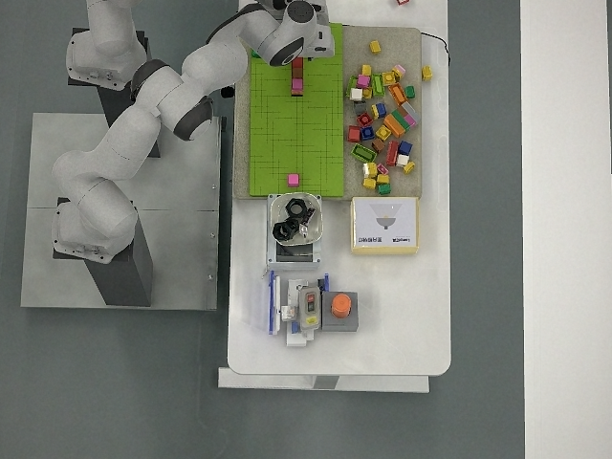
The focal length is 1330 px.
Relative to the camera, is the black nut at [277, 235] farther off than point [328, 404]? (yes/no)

No

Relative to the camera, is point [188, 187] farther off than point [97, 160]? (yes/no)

Yes

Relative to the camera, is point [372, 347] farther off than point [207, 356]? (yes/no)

No

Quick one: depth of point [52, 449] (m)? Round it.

4.1 m

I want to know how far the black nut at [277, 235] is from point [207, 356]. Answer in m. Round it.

0.9 m

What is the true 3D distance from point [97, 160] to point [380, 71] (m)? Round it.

0.9 m

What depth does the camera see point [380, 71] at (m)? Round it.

3.7 m

